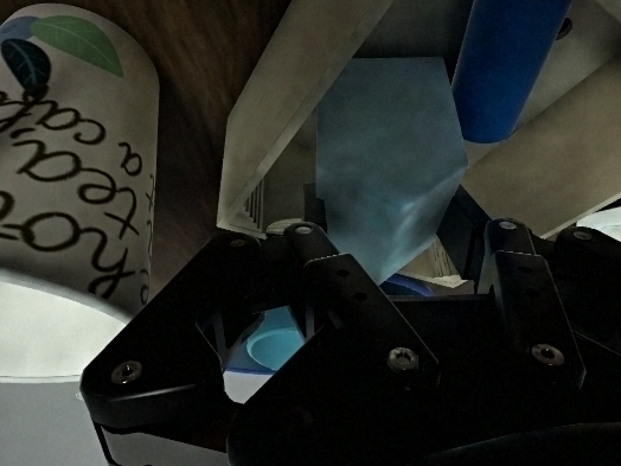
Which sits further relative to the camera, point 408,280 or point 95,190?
point 408,280

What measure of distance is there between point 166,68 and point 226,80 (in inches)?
0.98

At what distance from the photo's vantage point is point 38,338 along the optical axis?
15.8cm

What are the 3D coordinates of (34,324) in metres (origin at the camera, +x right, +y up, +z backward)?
(-0.100, -0.033, -0.160)

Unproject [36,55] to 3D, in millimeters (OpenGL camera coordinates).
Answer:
(-84, 55, -133)

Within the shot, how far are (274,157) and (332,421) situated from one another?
0.087 metres

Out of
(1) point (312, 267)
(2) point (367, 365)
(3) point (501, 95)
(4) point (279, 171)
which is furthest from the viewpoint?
(4) point (279, 171)

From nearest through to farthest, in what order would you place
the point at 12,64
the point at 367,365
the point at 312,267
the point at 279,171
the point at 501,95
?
the point at 367,365 → the point at 312,267 → the point at 12,64 → the point at 501,95 → the point at 279,171

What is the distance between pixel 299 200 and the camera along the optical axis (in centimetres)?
19.4

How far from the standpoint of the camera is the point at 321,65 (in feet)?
0.371

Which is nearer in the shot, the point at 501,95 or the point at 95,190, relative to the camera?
the point at 95,190

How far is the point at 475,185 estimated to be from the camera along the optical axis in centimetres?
22.4

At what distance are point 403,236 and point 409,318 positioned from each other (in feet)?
0.184

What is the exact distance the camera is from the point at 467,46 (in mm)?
150

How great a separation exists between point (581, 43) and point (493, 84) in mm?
53

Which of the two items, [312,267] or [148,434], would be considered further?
[312,267]

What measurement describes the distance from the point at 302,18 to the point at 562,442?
135 millimetres

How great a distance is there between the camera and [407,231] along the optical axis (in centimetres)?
14.3

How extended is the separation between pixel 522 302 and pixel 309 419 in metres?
0.048

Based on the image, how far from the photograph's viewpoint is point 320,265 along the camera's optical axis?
9.8 centimetres

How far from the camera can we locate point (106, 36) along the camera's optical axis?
15.4 centimetres

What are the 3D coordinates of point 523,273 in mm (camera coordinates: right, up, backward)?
(47, -9, -94)

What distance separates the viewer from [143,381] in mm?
75
